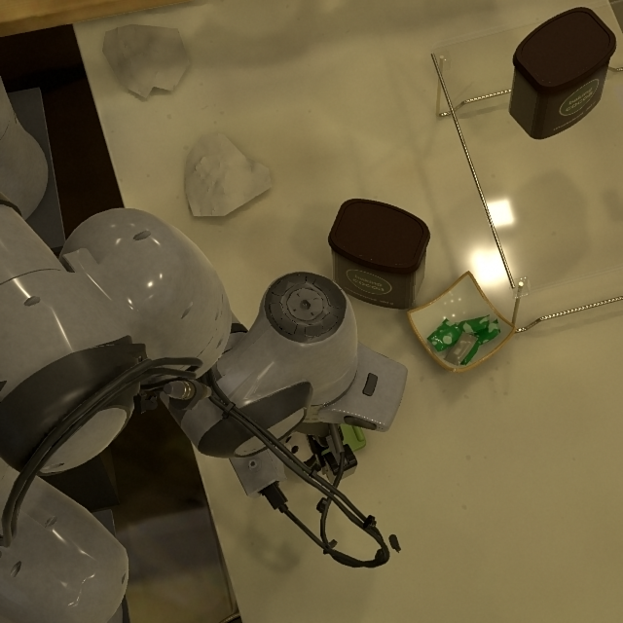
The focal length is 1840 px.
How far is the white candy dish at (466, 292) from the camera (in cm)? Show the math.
Real span ≈ 8.6 cm
Edge pixels: (427, 351), (489, 301)
Span in pixels = √((489 − 427)² + (351 − 301)²) = 80 px
Depth = focal length × real span / span in pixels = 1840 × 8.6 / 80 = 197.8 cm
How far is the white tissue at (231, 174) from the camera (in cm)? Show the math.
Real span ≈ 9.1 cm
Edge pixels: (186, 174), (269, 174)
Span in pixels = 269 − 186 = 83 px
Depth = focal length × real span / span in pixels = 1840 × 9.1 / 83 = 201.7 cm
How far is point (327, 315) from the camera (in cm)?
154.7
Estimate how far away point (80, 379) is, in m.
1.173
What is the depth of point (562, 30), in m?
1.799
